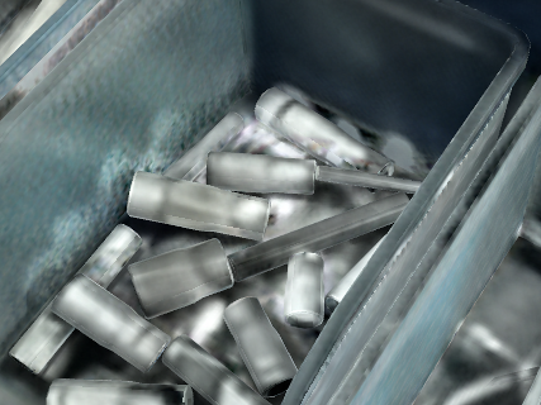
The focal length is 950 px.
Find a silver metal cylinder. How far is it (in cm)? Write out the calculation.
Pixel: (200, 363)
Opposite edges: (207, 400), (231, 372)
Apparent size = sqrt((231 - 207)**2 + (400 - 372)**2) = 37 px
Physical size ~ 1.2 cm
Distance = focal length * physical size / apparent size = 950 * 1.2 / 37 = 30.8 cm
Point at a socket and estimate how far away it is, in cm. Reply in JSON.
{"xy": [142, 403], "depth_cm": 30.5}
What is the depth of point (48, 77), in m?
0.290
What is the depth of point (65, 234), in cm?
32.9
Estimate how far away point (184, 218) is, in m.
0.336
